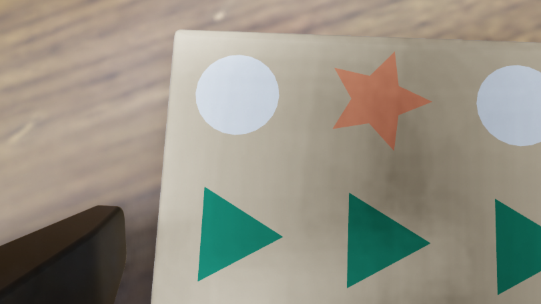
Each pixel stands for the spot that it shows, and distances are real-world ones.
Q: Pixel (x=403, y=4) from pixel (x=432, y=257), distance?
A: 8.4 centimeters.
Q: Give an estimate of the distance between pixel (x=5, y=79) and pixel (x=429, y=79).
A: 10.3 centimeters.
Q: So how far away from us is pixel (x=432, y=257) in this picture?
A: 8.5 centimeters.
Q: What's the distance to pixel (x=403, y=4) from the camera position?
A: 15.4 centimeters.
